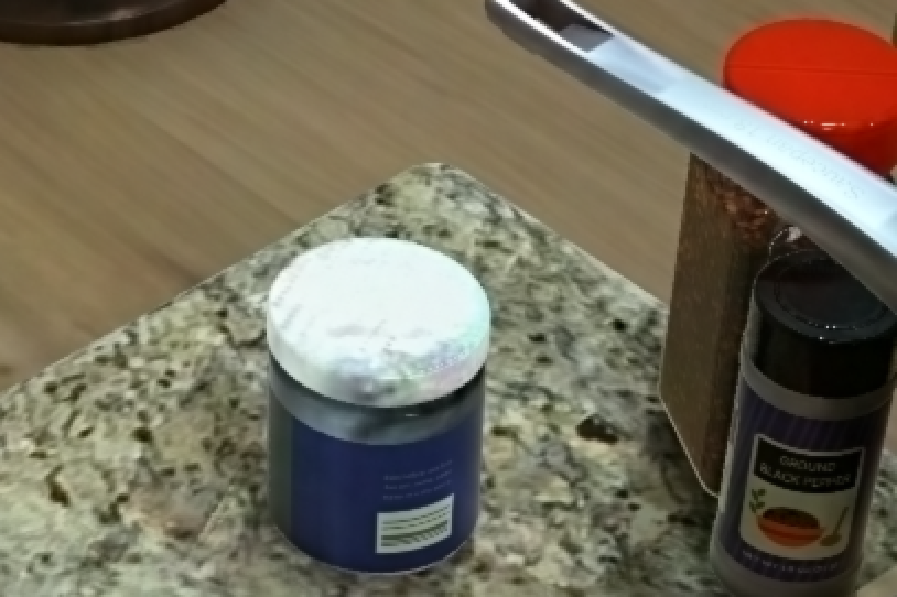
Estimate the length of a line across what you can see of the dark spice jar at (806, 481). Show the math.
Real span ~ 4.4 cm
Edge pixels: (725, 466), (874, 494)
Span in the image = sqrt((874 - 725)**2 + (494 - 466)**2) = 152 px
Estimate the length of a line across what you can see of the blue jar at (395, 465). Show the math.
Real span ~ 6.5 cm
Edge pixels: (266, 459), (480, 469)
Span in the image = sqrt((480 - 266)**2 + (469 - 459)**2) = 214 px
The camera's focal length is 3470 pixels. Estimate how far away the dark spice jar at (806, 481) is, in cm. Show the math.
Distance from the camera = focal length * real span / span in the image = 3470 * 4.4 / 152 = 100.4 cm
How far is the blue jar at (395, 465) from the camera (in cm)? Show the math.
Distance from the camera = focal length * real span / span in the image = 3470 * 6.5 / 214 = 105.4 cm
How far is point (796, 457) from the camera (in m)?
1.006
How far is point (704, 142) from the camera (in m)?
0.952
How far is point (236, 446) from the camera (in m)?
1.108
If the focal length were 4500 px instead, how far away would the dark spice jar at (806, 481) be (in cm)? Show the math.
Distance from the camera = focal length * real span / span in the image = 4500 * 4.4 / 152 = 130.3 cm
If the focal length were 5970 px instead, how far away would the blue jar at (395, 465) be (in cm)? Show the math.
Distance from the camera = focal length * real span / span in the image = 5970 * 6.5 / 214 = 181.3 cm
